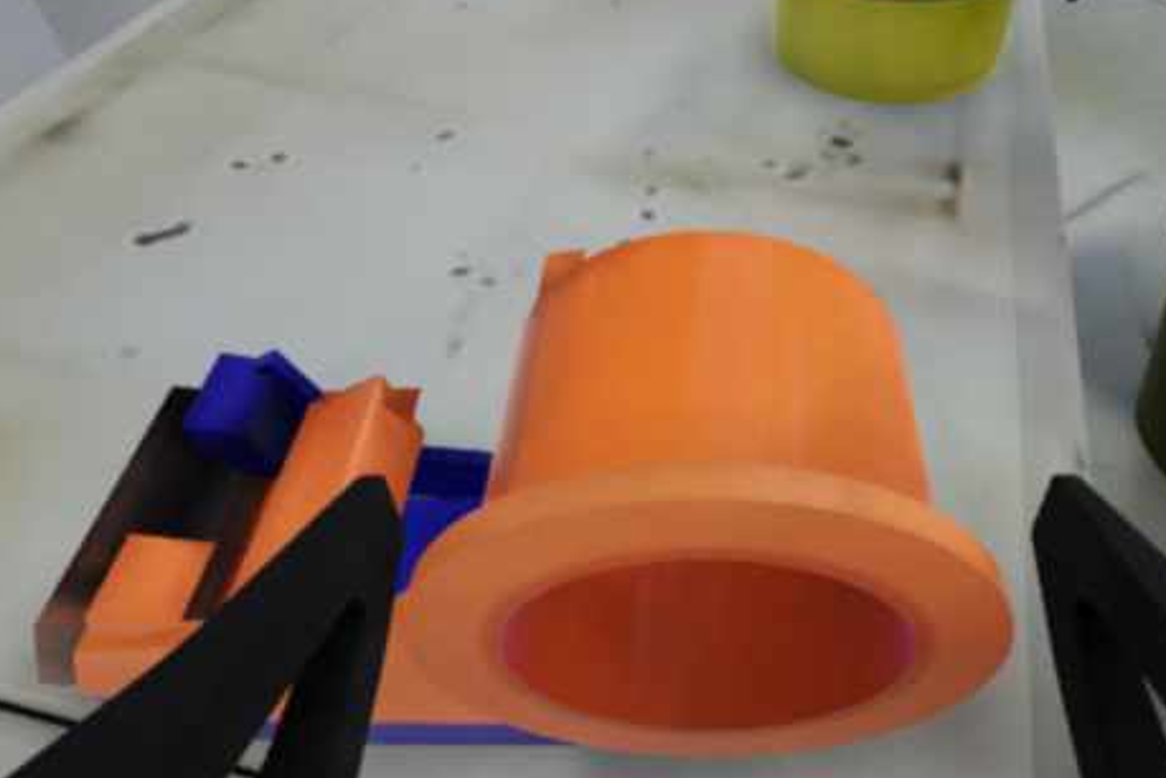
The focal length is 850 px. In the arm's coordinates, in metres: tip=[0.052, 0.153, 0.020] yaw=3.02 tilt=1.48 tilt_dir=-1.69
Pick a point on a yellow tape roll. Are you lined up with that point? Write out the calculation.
Yellow tape roll: pixel (857, 16)
Going straight down, the gripper lands at: (717, 664)
Error right in the image: about 0.051 m
Error up in the image: about 0.225 m
Image right, in the arm's axes = (cos(yaw), sin(yaw)) = (cos(3.02), sin(3.02)) = (-0.993, 0.121)
Image up, in the arm's axes = (-sin(yaw), cos(yaw)) = (-0.121, -0.993)
Move = error right * image right + error up * image up = 0.051 * (-0.993, 0.121) + 0.225 * (-0.121, -0.993) = (-0.078, -0.217) m
Goal = tip + move = (0.052, 0.153) + (-0.078, -0.217) = (-0.026, -0.064) m
Length of the move = sqrt((-0.078)^2 + (-0.217)^2) = 0.231 m
Lined up (within 0.02 m)? 0.231 >= 0.02, so no
